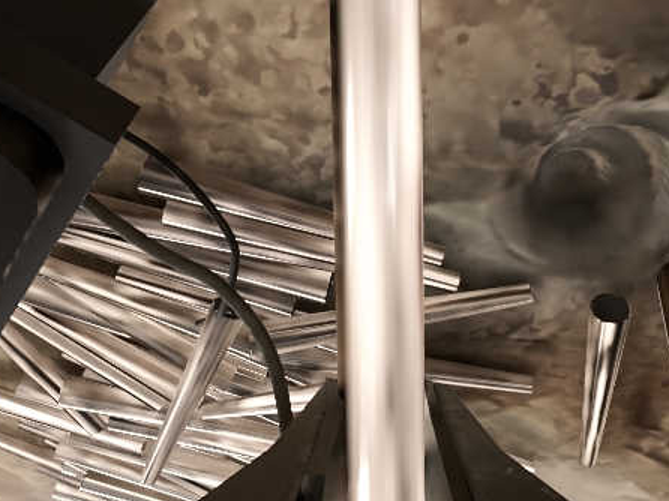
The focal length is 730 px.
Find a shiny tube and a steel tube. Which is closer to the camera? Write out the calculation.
Shiny tube: at (392, 434), depth ~ 12.6 cm
Steel tube: at (602, 342), depth ~ 38.3 cm
Compare the depths: 12.6 < 38.3
Closer to the camera: shiny tube
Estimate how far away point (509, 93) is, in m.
0.32
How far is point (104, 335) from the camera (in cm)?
46.2
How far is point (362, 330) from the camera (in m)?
0.11
